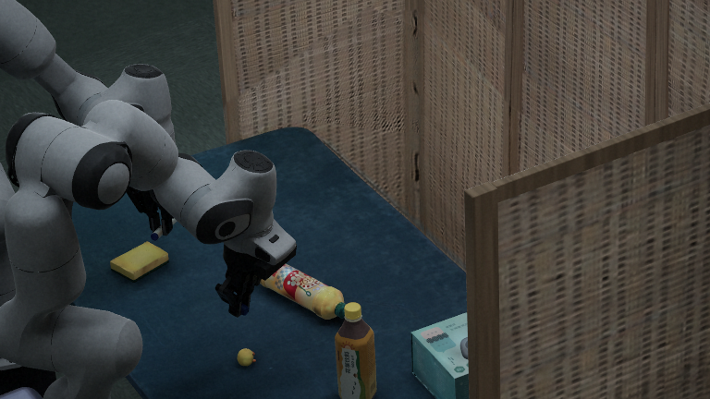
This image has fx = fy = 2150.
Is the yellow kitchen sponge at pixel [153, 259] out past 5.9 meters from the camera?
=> No
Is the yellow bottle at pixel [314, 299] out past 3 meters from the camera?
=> Yes
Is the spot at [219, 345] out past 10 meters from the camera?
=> No
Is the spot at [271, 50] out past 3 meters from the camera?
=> Yes
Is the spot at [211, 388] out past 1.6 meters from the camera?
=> Yes
